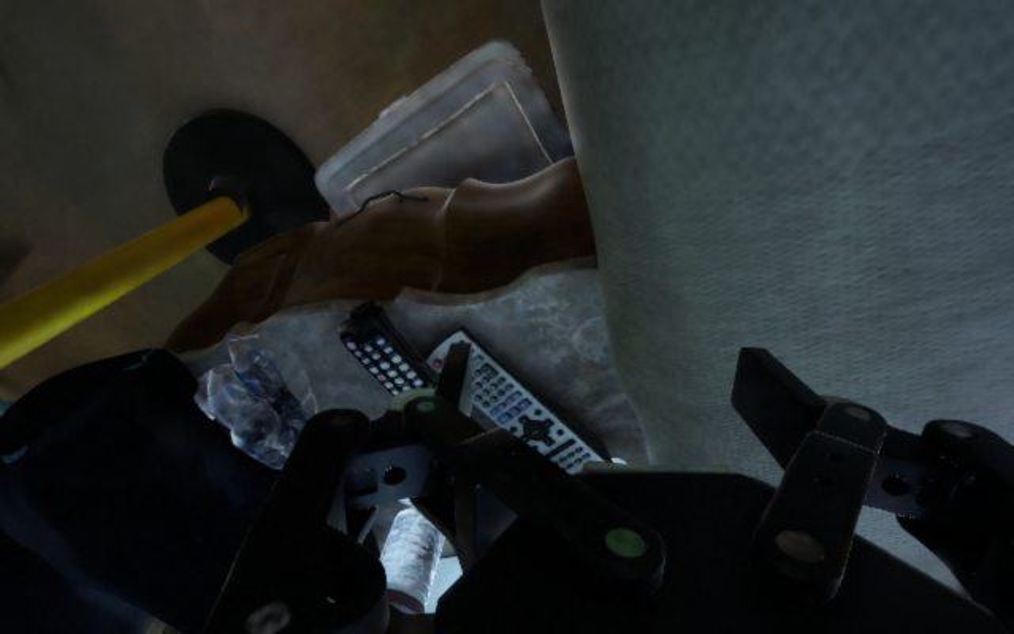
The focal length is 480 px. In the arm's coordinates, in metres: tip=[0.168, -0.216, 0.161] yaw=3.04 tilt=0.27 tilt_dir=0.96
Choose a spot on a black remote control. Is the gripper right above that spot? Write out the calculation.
Black remote control: at (382, 362)
Where the gripper would land: (598, 229)
Offset right in the picture ≈ -0.162 m
Offset up in the picture ≈ -0.151 m
Picture right, in the arm's axes = (cos(yaw), sin(yaw)) = (cos(3.04), sin(3.04)) = (-0.995, 0.101)
Picture up, in the arm's axes = (-sin(yaw), cos(yaw)) = (-0.101, -0.995)
Move = offset right * picture right + offset up * picture up = -0.162 * (-0.995, 0.101) + (-0.151) * (-0.101, -0.995) = (0.176, 0.134) m
Target = tip + move = (0.168, -0.216) + (0.176, 0.134) = (0.344, -0.082) m
Distance to move = sqrt(0.176^2 + 0.134^2) = 0.221 m
Lined up (within 0.02 m)? 0.221 >= 0.02, so no
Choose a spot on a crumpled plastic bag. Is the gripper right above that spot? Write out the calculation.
Crumpled plastic bag: at (265, 363)
Where the gripper would land: (598, 229)
Offset right in the picture ≈ -0.262 m
Offset up in the picture ≈ -0.157 m
Picture right, in the arm's axes = (cos(yaw), sin(yaw)) = (cos(3.04), sin(3.04)) = (-0.995, 0.101)
Picture up, in the arm's axes = (-sin(yaw), cos(yaw)) = (-0.101, -0.995)
Move = offset right * picture right + offset up * picture up = -0.262 * (-0.995, 0.101) + (-0.157) * (-0.101, -0.995) = (0.277, 0.130) m
Target = tip + move = (0.168, -0.216) + (0.277, 0.130) = (0.445, -0.086) m
Distance to move = sqrt(0.277^2 + 0.130^2) = 0.306 m
Lined up (within 0.02 m)? 0.306 >= 0.02, so no
